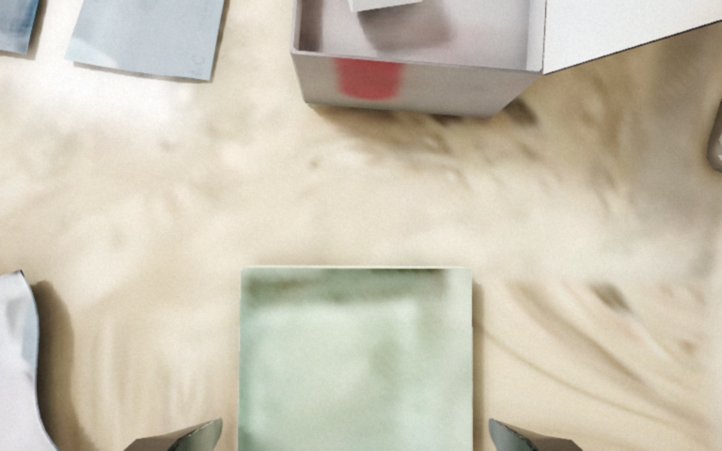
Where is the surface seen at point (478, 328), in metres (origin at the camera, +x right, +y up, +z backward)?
(0.045, -0.039, -0.175)

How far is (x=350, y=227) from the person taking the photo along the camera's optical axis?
17.5 cm

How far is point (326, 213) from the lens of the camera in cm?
17.5

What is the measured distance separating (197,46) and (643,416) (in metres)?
0.22

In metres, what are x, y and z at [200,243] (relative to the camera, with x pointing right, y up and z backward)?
(-0.061, -0.007, -0.172)

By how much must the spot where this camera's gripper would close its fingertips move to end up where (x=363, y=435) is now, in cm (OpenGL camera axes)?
(0.3, -0.5, 0.0)

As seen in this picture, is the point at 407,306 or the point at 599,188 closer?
the point at 407,306

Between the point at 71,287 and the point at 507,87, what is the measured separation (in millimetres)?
170

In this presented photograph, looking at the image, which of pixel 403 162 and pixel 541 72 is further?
pixel 403 162

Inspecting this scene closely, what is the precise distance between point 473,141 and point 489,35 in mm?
43

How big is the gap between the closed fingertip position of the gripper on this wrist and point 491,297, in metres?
0.07

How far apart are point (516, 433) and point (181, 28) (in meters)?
0.18

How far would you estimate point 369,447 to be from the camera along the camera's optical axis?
0.508 feet

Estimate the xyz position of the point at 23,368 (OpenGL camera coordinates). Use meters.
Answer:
(-0.116, -0.049, -0.157)

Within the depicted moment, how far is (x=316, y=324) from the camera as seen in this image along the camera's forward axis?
0.16 m

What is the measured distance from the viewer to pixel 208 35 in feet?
0.57

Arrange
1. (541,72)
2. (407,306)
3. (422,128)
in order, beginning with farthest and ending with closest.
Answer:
(422,128)
(407,306)
(541,72)

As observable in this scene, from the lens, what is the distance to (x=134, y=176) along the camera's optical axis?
173 millimetres

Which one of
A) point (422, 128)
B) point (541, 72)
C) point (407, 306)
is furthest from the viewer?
point (422, 128)

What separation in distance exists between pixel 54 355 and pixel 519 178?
188 millimetres

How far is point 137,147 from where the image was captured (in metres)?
0.17

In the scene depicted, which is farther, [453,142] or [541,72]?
[453,142]

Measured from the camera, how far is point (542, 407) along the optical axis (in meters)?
0.17

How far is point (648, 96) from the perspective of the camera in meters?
0.18

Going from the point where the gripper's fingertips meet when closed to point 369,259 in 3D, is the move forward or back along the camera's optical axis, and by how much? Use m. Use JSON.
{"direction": "forward", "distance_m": 0.020}

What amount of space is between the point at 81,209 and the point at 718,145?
24.4 centimetres

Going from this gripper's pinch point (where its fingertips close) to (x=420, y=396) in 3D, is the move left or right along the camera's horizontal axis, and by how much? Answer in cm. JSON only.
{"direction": "right", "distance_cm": 2.2}
